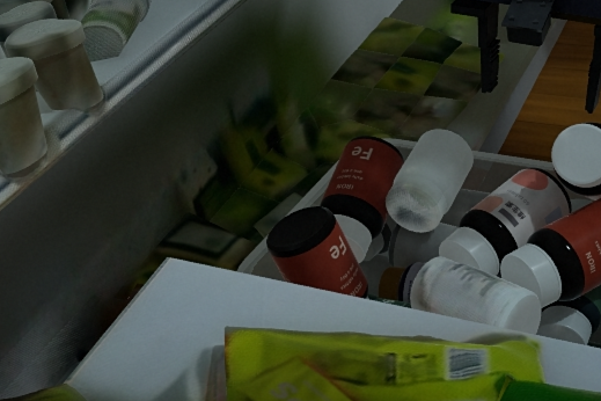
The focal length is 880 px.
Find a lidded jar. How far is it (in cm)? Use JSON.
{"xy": [49, 55], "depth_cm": 67.5}
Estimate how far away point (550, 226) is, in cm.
67.0
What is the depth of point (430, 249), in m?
0.77
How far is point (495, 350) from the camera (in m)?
0.41
